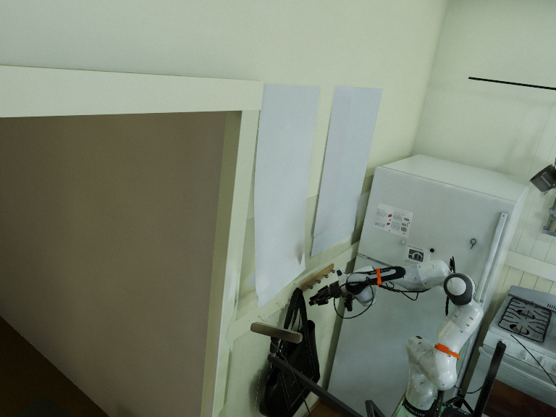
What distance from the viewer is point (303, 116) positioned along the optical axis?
5.314 ft

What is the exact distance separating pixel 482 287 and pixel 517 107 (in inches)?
47.84

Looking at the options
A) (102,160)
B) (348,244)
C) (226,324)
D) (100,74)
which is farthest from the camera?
(348,244)

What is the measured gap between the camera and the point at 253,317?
1.744m

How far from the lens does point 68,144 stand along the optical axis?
2.176 meters

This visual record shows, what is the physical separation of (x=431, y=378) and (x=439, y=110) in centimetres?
185.5

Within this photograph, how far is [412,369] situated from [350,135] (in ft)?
3.561

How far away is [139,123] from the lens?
1806 millimetres

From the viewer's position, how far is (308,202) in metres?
1.881

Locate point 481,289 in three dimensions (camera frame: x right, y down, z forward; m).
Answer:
(0.999, 0.396, 2.038)

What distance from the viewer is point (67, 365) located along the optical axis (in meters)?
2.749

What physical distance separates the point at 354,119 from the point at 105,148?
1.205 meters

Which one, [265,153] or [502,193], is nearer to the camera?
[265,153]

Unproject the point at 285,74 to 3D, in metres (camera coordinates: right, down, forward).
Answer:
(0.027, -0.469, 1.449)

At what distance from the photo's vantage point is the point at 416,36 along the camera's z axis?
235.2cm

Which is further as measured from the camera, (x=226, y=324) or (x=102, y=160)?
(x=102, y=160)

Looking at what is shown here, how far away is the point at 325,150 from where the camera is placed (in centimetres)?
186.4
